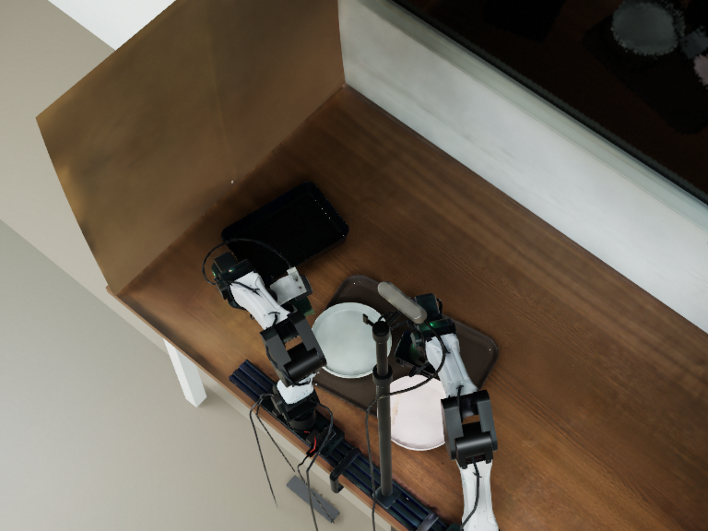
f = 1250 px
### For the spot at (253, 123) and the spot at (554, 46), how much farther from the camera is the first?
A: 0.43 m
B: 1.07 m
C: 0.68 m
D: 1.68 m
A

### what is distance of the spot at (452, 146) to the camera
A: 3.08 m
B: 5.24 m
C: 15.19 m
D: 8.92 m
A

### Distance of the spot at (685, 203) from the lens?
A: 1.59 m
B: 2.61 m
B

